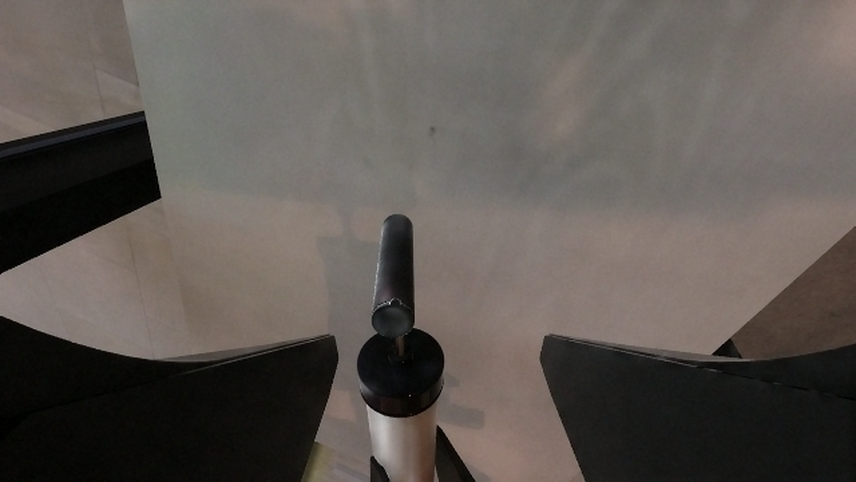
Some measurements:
- Along the approach direction, how far must the gripper still advance to reach pixel (775,248), in cm? Reply in plain English.
- 7.1 cm or so.
- Along the approach direction, how far must the gripper still advance to reach pixel (349,131), in cm? Reply in plain English.
- 13.0 cm or so.
- Along the approach direction, how far must the gripper still advance to reach pixel (292,256), in cm? Reply in plain English.
- 14.5 cm or so.
- Relative to the gripper, is pixel (349,131) on the left?
- Yes
